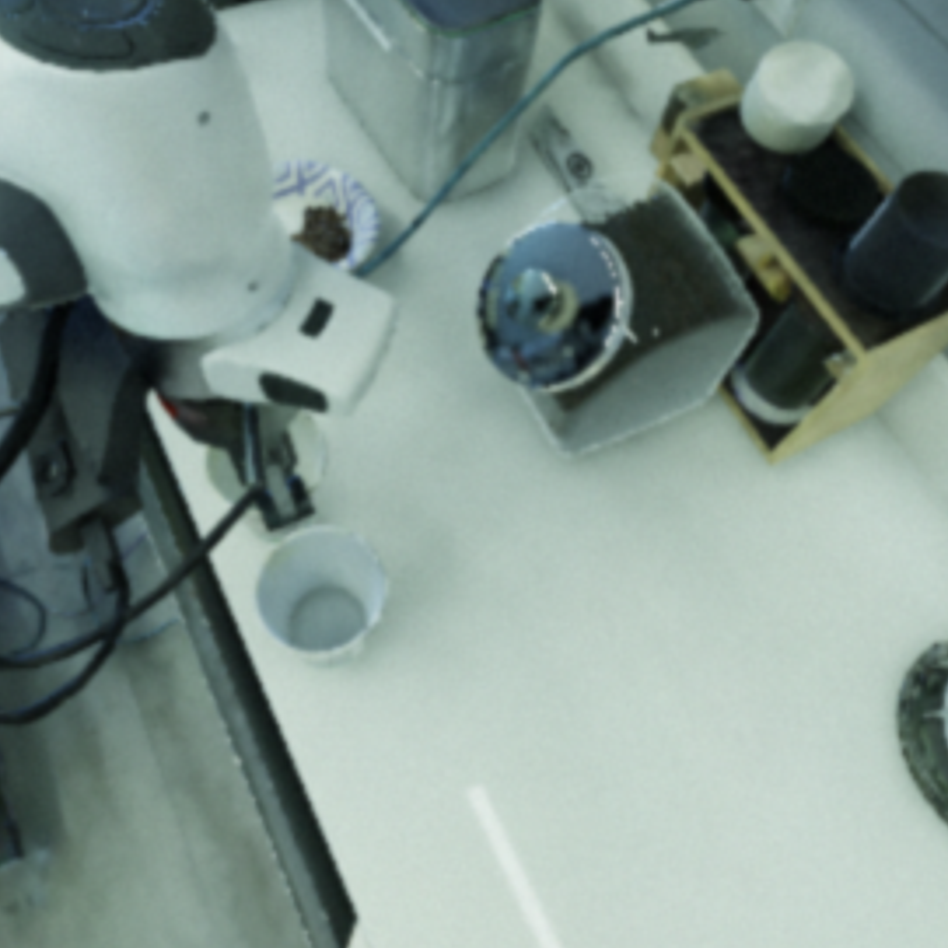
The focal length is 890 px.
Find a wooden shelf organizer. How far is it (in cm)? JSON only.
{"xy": [708, 110], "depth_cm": 73.7}
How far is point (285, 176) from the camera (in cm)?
87.7
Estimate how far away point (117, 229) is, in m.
0.32
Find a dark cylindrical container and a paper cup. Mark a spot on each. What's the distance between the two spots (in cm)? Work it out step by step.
Dark cylindrical container: pixel (907, 278), depth ≈ 62.9 cm
Paper cup: pixel (320, 617), depth ≈ 69.3 cm
Gap in the image plane ≈ 49.7 cm
Depth gap = 69.3 − 62.9 = 6.4 cm
Straight-line distance = √(gap in the image plane² + depth gap²) = √(49.7² + 6.4²) = 50.1 cm
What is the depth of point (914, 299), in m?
0.65
